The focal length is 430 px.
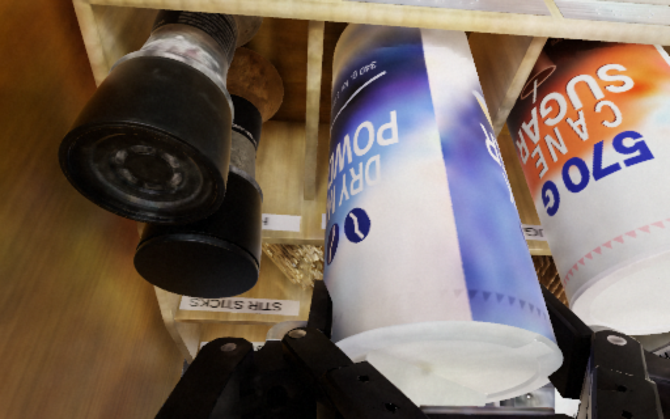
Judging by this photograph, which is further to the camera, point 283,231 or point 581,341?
point 283,231

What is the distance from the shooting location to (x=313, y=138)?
238 mm

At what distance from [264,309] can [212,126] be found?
0.186m

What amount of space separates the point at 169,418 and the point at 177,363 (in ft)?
1.065

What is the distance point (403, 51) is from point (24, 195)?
0.530 ft

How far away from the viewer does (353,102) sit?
0.186m

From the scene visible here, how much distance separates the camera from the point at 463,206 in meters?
0.137

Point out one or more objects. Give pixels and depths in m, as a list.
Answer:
- seasoning container [158, 177]: 0.170 m

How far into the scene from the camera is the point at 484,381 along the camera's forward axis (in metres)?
0.147

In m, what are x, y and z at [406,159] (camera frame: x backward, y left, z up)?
(-0.151, -0.025, 0.018)

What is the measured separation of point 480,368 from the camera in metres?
0.136

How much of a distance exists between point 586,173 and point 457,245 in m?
0.077

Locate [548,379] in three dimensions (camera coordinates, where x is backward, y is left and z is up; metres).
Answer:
(-0.136, -0.067, -0.053)

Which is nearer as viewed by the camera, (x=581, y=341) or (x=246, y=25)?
(x=581, y=341)

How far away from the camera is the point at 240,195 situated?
0.213 meters

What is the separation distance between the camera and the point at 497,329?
0.112 m

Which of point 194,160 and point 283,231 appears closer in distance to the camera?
point 194,160

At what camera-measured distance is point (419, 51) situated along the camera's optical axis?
190 mm
